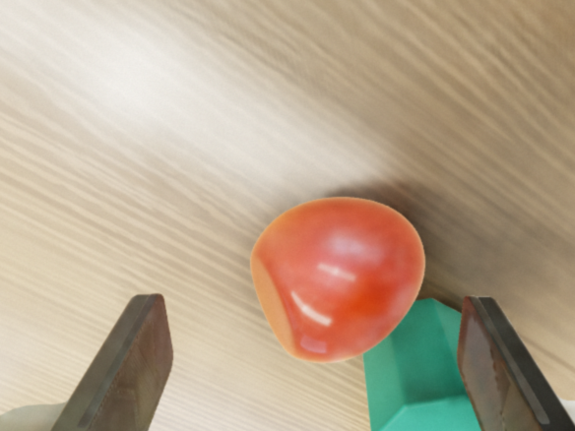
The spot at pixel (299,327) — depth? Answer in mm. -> Its depth is about 100 mm.
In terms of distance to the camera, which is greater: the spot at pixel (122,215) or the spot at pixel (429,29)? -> That would be the spot at pixel (122,215).
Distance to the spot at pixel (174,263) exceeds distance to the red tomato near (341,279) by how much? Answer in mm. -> My estimate is 48 mm.
